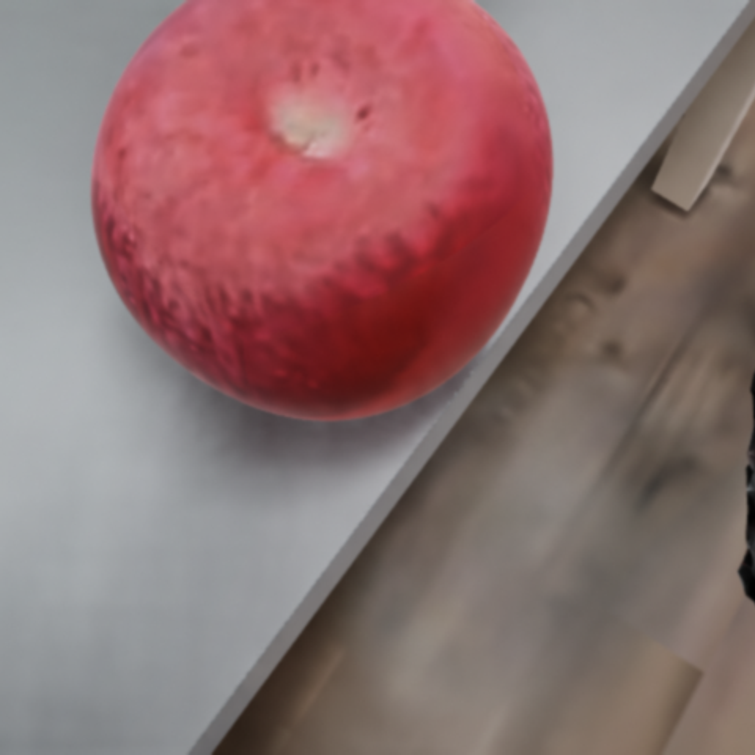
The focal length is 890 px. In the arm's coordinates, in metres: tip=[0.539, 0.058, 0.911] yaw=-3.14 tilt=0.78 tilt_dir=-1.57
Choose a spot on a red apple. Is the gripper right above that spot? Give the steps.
Red apple: at (220, 227)
Going straight down, the gripper lands at: (411, 653)
Offset right in the picture: about -0.010 m
Offset up in the picture: about 0.038 m
Picture right, in the arm's axes = (cos(yaw), sin(yaw)) = (cos(-3.14), sin(-3.14)) = (-1.000, -0.002)
Picture up, in the arm's axes = (-sin(yaw), cos(yaw)) = (0.002, -1.000)
Move = offset right * picture right + offset up * picture up = -0.010 * (-1.000, -0.002) + 0.038 * (0.002, -1.000) = (0.010, -0.038) m
Goal = tip + move = (0.539, 0.058) + (0.010, -0.038) = (0.549, 0.020) m
Length of the move = sqrt(0.010^2 + (-0.038)^2) = 0.039 m
Lined up (within 0.02 m)? 0.039 >= 0.02, so no
